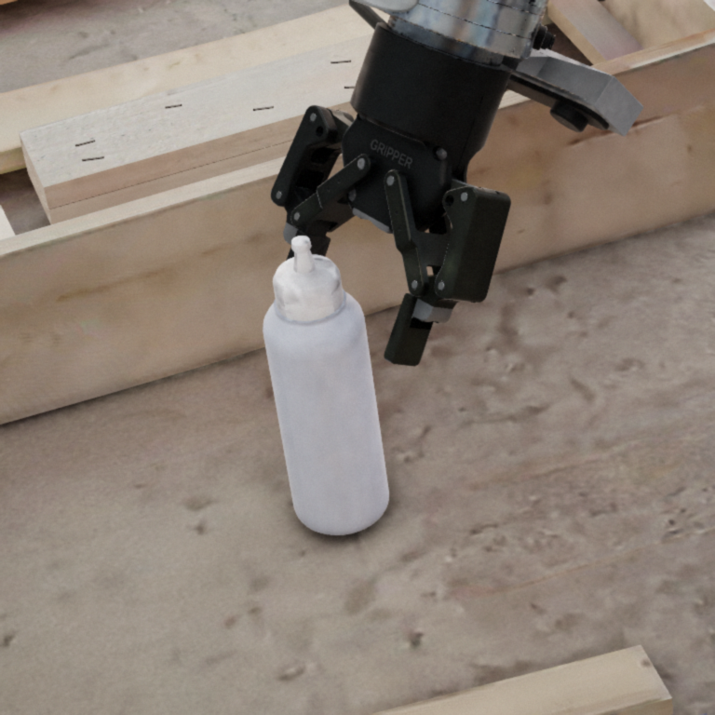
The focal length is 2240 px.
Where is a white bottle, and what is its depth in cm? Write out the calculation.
Position in the image: (324, 435)
Edges: (278, 421), (377, 406)
Size in the image = √((377 − 278)² + (421 − 406)²) = 100 px
True size ≈ 5.4 cm
Depth = focal length × true size / size in the image = 2240 × 5.4 / 100 = 121.0 cm
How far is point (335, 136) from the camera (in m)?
1.212
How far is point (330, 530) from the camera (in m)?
1.254
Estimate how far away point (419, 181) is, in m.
1.160
